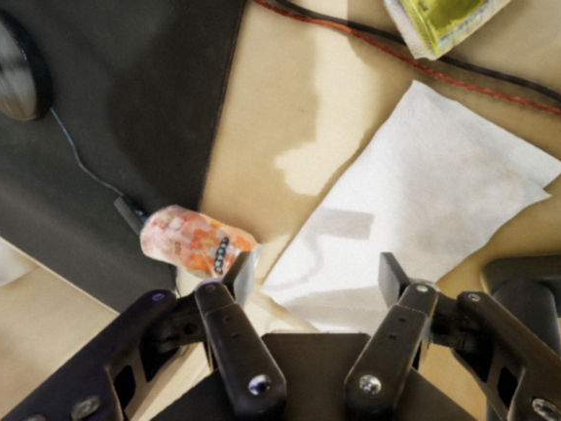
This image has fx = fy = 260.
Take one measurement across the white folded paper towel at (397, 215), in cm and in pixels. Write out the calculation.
True size ≈ 12.9 cm
Edge pixels: (342, 174), (459, 263)
Size in the image = √((459 - 342)² + (263 - 174)²) = 147 px
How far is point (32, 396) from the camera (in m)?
0.063
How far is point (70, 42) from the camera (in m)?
0.275
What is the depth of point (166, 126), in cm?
28.3
